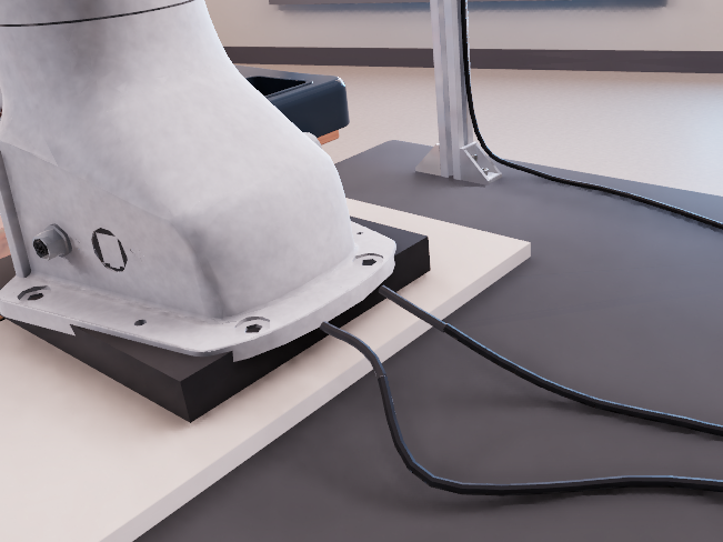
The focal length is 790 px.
[INFO] closer: the spot at pixel <229, 399> or the spot at pixel <116, 499>: the spot at pixel <116, 499>
[INFO] camera-to-spot at pixel <122, 101> distance: 38.1 centimeters
[INFO] straight-line distance the spot at pixel <229, 399> to the spot at pixel <122, 101>: 14.9 centimeters
[INFO] the spot at pixel <616, 399> distance from viewpoint: 34.8 centimeters
[INFO] camera-to-spot at pixel <218, 260> distance: 36.4 centimeters
[INFO] the spot at pixel <304, 469> camera distance: 33.0 centimeters
[INFO] the spot at pixel <3, 441> camera depth: 35.6 centimeters
